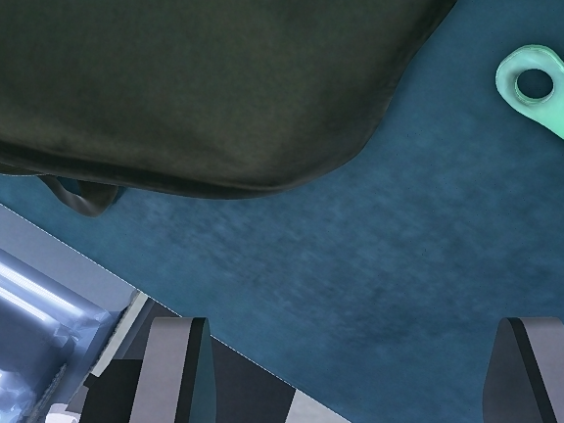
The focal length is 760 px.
630 mm: is pixel (x=424, y=138) farther than that from the camera? Answer yes or no.
No
Which sits further from the lens, pixel (x=512, y=40) or pixel (x=446, y=207)?
Pixel (x=446, y=207)
Depth estimate for pixel (x=26, y=282), please. Report lengths in millimeters.
607 mm
From the camera, how far is pixel (x=44, y=361) in millimeters?
608 mm
If I drew a straight line from pixel (x=524, y=252) to pixel (x=32, y=305), how long would it be in millimeters?
398 mm
At what distance from the camera does pixel (x=524, y=252) appear in millimeters?
390 mm
What is the distance between the camera and pixel (x=32, y=305) in millimeters?
615 mm
